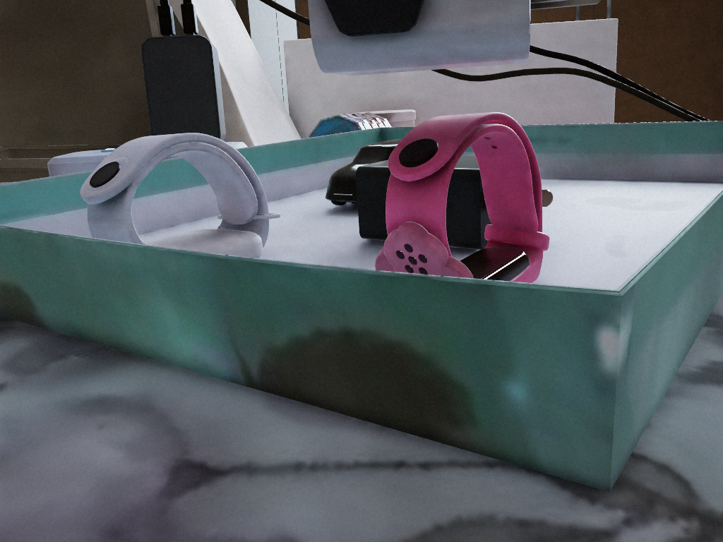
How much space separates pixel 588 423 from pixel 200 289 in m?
0.077

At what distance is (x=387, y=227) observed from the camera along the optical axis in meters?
0.154

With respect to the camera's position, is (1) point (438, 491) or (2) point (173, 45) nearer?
(1) point (438, 491)

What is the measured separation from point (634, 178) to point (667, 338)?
0.874 feet

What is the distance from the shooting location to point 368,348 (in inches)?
4.56

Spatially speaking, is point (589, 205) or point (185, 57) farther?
point (185, 57)

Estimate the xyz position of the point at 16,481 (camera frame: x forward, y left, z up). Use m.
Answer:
(0.113, 0.058, -0.035)

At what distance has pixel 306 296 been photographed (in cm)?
11.7

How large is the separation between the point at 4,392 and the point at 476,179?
152mm

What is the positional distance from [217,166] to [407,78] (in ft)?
1.913

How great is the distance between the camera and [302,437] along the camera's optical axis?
122 millimetres

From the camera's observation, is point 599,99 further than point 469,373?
Yes

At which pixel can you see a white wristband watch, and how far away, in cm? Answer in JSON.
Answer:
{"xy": [119, 178], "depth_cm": 19.0}

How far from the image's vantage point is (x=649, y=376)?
11.3cm

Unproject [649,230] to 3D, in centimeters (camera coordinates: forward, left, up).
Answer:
(25.0, -10.7, 1.5)

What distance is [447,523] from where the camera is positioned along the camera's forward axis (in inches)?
3.79

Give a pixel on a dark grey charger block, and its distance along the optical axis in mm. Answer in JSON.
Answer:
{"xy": [176, 85], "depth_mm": 413}

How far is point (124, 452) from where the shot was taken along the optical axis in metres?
0.120

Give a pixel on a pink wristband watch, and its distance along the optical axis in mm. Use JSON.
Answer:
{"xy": [423, 187], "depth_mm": 147}

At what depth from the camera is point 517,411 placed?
0.105 m
